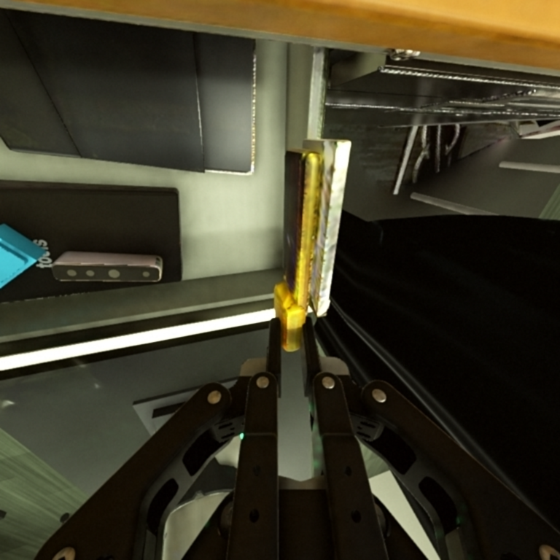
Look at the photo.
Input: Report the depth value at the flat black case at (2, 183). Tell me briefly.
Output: Roughly 18.0 centimetres from the viewpoint.
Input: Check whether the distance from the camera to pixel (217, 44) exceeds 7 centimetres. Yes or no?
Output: yes
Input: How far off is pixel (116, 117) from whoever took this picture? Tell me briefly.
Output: About 17.6 centimetres from the camera.
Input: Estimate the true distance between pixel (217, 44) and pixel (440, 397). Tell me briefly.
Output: 86.7 centimetres
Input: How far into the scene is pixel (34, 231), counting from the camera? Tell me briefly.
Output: Close to 19.1 centimetres.
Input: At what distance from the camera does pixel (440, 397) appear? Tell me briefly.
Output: Roughly 64.6 centimetres from the viewpoint.
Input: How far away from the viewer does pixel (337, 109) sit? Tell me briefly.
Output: Roughly 39.0 centimetres from the viewpoint.
